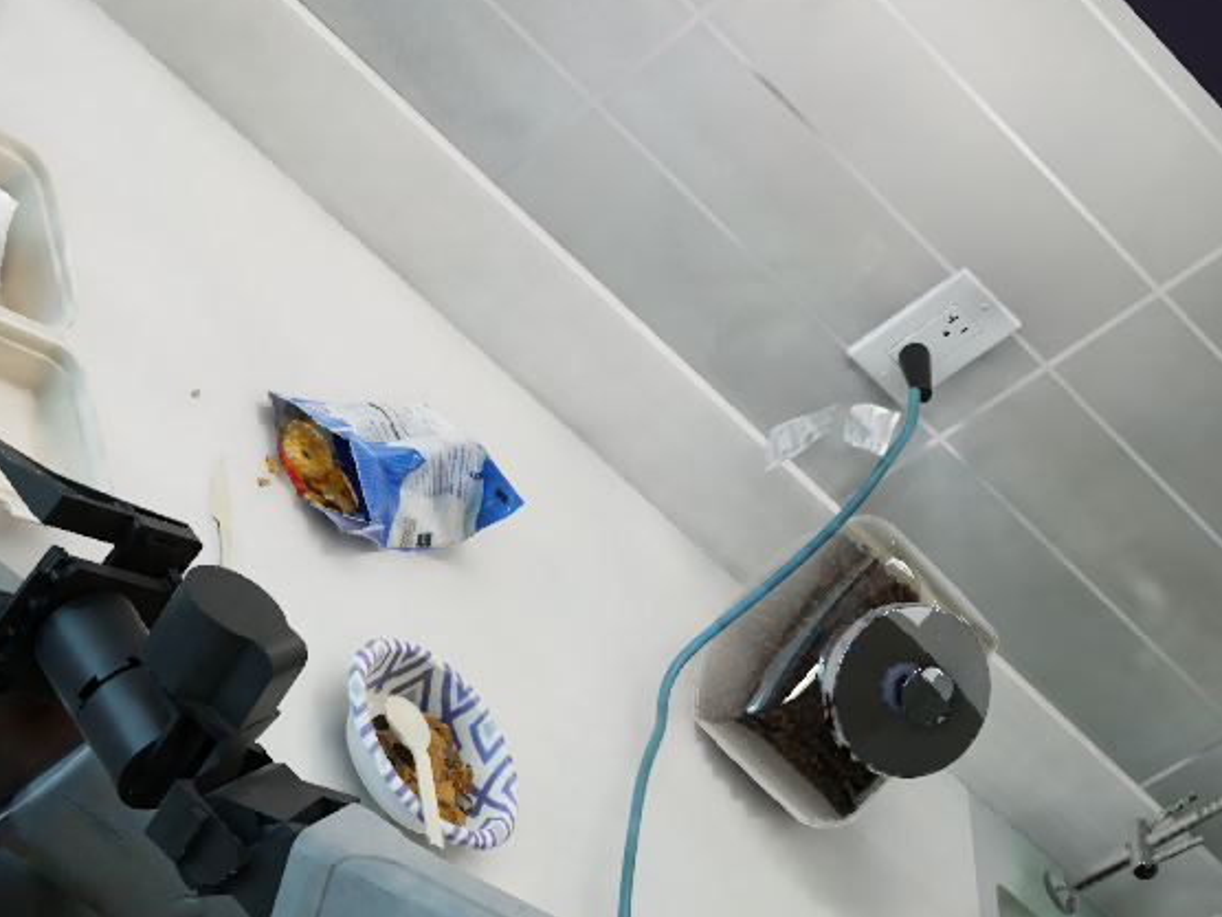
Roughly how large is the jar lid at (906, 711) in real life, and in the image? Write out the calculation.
True span ≈ 12.8 cm
Endpoints: (906, 603), (906, 778)
Apparent span = 778 - 603 = 175 px
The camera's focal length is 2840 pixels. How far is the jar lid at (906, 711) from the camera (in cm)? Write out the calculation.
Depth = focal length × true span / apparent span = 2840 × 12.8 / 175 = 207.7 cm
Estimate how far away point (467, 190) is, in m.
2.124
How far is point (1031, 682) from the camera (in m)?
2.385
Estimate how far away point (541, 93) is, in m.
2.085
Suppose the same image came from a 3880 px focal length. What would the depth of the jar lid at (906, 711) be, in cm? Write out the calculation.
Depth = focal length × true span / apparent span = 3880 × 12.8 / 175 = 283.8 cm
